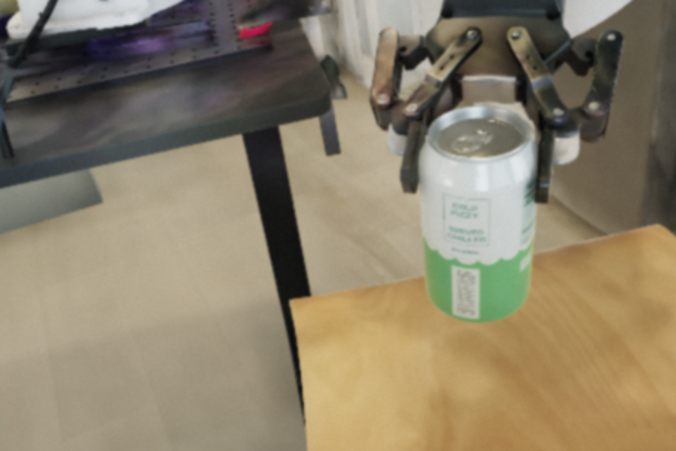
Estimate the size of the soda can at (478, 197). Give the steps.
Real span ~ 12.8 cm
Edges: (478, 105), (478, 323)
Span in pixels = 323 - 105 = 218 px
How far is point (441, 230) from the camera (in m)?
0.38
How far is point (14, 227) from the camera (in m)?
2.03
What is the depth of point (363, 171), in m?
2.03
